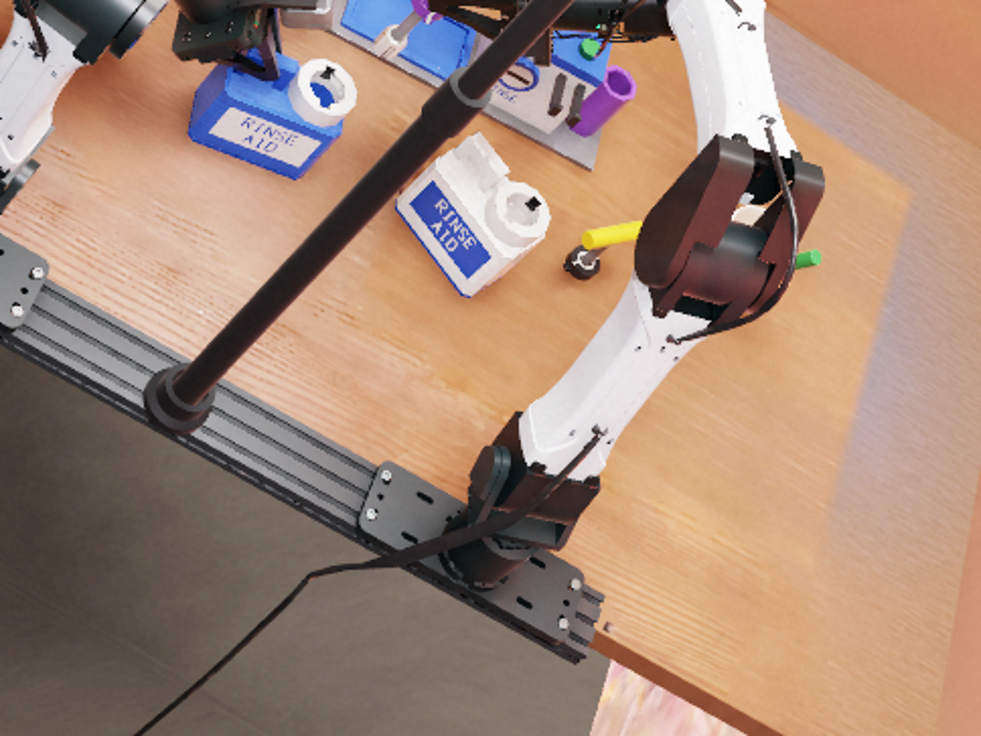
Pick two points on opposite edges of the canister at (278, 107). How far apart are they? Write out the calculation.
Actual size: about 12.6 cm
Edges: (205, 80), (342, 132)
Size in pixels = sqrt((342 - 205)^2 + (132 - 80)^2) = 147 px
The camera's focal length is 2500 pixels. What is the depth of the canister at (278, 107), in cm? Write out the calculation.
Depth = focal length * actual size / size in pixels = 2500 * 12.6 / 147 = 214.3 cm
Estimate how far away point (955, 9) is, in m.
2.528
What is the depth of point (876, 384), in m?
2.404
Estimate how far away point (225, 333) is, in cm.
185.4
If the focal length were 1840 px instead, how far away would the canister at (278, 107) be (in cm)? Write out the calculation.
Depth = focal length * actual size / size in pixels = 1840 * 12.6 / 147 = 157.7 cm
